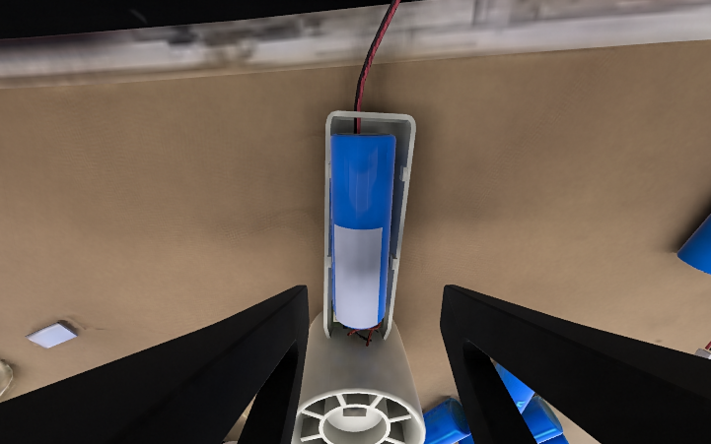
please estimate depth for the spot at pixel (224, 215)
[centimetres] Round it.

12 centimetres

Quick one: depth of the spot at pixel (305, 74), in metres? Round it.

0.09 metres

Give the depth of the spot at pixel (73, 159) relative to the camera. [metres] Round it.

0.10 metres

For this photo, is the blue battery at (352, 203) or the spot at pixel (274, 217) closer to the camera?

the blue battery at (352, 203)

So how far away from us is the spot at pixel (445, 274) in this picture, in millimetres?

134 millimetres

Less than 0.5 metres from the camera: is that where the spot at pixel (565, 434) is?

yep

